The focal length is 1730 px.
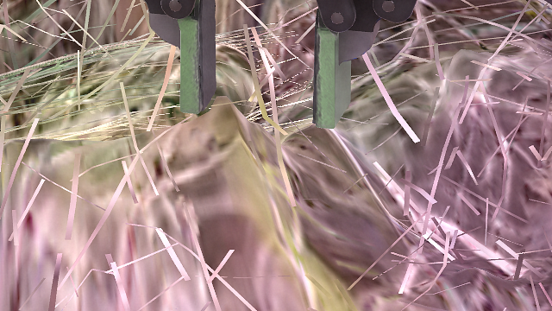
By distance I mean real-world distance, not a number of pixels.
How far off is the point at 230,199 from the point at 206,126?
0.127ft

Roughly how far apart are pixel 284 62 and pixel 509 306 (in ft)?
0.646

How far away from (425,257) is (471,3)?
182 mm

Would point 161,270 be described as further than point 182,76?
Yes

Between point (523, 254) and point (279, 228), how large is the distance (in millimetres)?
121

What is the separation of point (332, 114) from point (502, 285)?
24.6 centimetres

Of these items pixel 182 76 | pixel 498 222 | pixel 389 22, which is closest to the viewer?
pixel 182 76

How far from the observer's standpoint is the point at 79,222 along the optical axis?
812 mm

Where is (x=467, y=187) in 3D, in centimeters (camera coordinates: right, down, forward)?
(10.0, 1.7, 90.2)

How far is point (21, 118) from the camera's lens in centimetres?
86.6

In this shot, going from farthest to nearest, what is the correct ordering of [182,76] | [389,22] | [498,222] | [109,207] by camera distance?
[389,22], [498,222], [109,207], [182,76]

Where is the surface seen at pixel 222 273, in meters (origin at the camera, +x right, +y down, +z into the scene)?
(-0.026, 0.056, 0.818)

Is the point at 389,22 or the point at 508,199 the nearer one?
the point at 508,199

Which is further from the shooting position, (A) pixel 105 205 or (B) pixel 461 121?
(B) pixel 461 121

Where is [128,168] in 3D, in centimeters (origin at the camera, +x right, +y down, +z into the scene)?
(-6.9, 0.6, 81.1)

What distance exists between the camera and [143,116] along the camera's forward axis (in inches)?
34.32

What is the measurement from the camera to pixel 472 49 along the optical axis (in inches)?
37.50

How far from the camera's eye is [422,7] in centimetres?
96.9

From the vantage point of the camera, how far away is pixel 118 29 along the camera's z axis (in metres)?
0.949

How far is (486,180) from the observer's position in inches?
35.49

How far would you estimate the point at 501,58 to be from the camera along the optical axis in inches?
36.78

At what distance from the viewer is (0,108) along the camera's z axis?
34.22 inches
